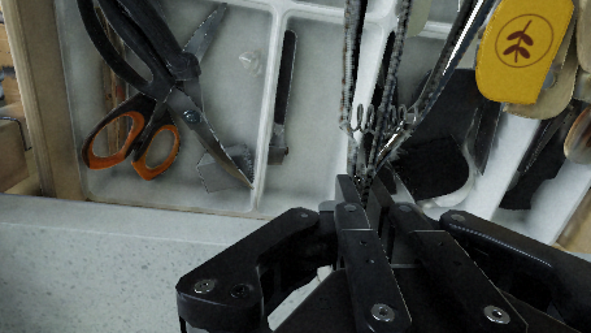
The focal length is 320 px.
<question>Which is farther out, the yellow spatula near (530, 20) or the orange handled kitchen scissors near (144, 116)?</question>
<answer>the orange handled kitchen scissors</answer>
<question>Give the depth of the metal utensil near (352, 24) relative to the camera.</question>
<answer>4.5 inches</answer>
<question>Kindly provide the distance between the orange handled kitchen scissors near (144, 116) and the metal utensil near (352, 24).</question>
<answer>10.9 inches</answer>
<question>Camera-to-open drawer near (46, 72) range?</question>
<answer>10.7 inches</answer>
